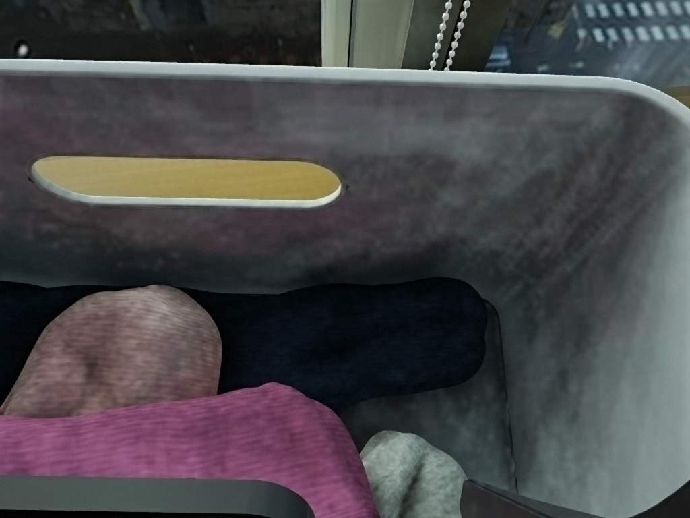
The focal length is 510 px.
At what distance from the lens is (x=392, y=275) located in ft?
0.794

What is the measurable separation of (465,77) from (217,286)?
6.61 inches

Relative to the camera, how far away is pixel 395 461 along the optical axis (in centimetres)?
19.1

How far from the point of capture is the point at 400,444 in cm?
19.7

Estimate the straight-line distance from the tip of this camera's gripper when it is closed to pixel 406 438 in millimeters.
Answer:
55

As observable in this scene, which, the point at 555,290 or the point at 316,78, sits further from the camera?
the point at 555,290

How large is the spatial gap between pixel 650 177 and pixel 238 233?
142 millimetres

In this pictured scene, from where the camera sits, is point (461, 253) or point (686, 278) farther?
point (461, 253)

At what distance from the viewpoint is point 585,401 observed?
17.9 cm

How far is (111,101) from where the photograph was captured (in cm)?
13.6

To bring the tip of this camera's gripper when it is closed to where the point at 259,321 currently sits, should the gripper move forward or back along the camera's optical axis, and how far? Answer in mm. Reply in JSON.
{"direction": "forward", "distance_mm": 69}

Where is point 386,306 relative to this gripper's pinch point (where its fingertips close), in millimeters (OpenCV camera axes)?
(19, -49, 55)

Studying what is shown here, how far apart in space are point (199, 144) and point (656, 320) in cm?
14.0

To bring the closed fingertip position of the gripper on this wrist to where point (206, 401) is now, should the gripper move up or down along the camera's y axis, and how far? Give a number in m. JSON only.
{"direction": "up", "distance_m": 0.025}

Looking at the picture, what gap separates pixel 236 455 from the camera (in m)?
0.148

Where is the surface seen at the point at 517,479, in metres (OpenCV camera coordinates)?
(0.079, 0.102, 0.236)

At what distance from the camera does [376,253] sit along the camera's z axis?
22.0 centimetres

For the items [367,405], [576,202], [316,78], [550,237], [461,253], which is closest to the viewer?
[316,78]

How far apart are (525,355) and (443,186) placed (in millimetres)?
101

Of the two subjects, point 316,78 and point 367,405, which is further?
point 367,405

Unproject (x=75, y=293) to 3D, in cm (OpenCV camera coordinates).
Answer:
(-11.5, 1.5, 22.0)

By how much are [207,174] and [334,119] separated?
6.83 inches

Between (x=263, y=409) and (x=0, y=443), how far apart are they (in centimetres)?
6.8

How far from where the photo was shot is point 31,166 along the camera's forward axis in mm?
163

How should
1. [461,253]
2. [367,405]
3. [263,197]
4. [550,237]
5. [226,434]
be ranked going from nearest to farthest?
[226,434]
[550,237]
[461,253]
[367,405]
[263,197]

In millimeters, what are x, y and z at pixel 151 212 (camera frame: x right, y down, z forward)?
(-71, -17, 190)

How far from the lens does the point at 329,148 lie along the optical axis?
15.4 centimetres
